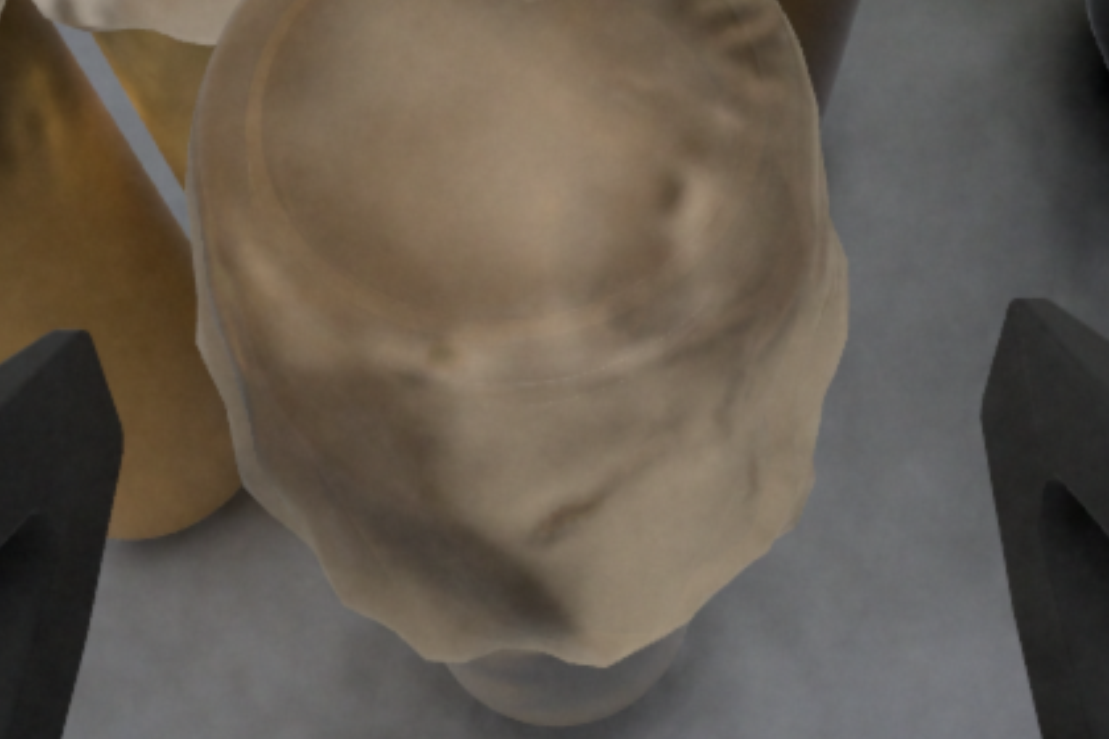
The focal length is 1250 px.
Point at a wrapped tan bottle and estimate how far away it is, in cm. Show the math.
Pixel: (489, 151)
Endpoints: (190, 234), (820, 150)
Size in pixels = sqrt((820 - 190)^2 + (234 - 150)^2) = 636 px
True size: about 4.9 cm
Distance = focal length * true size / size in pixels = 1250 * 4.9 / 636 = 9.6 cm
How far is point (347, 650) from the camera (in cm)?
25.8
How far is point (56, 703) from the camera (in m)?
0.10
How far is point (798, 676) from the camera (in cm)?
25.5
